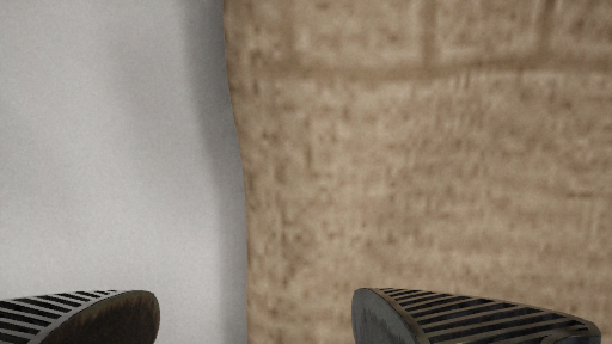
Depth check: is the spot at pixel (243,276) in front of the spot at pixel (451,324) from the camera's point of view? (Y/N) N
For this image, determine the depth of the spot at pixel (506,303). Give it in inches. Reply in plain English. 4.3 in.
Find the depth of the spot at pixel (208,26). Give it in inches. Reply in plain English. Somewhere near 5.8 in.
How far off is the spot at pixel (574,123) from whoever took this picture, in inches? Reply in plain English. About 5.8 in from the camera.
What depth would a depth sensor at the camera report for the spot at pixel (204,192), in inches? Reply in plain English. Depth: 6.2 in.
